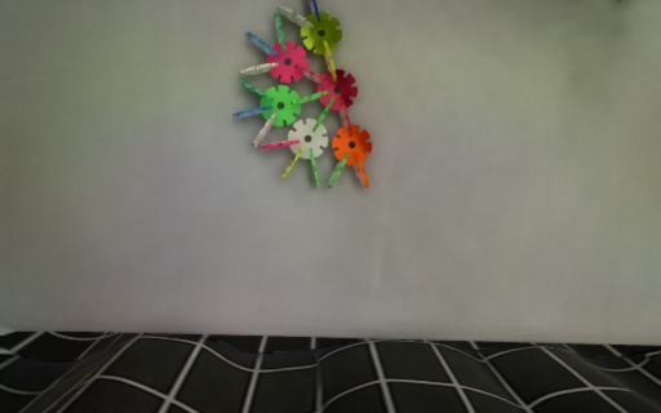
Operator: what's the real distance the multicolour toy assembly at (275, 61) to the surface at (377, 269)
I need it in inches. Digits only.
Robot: 7.5
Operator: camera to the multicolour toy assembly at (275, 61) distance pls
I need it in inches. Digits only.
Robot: 15.6
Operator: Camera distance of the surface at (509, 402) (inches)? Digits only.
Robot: 14.1
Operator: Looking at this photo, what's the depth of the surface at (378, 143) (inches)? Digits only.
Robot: 16.6
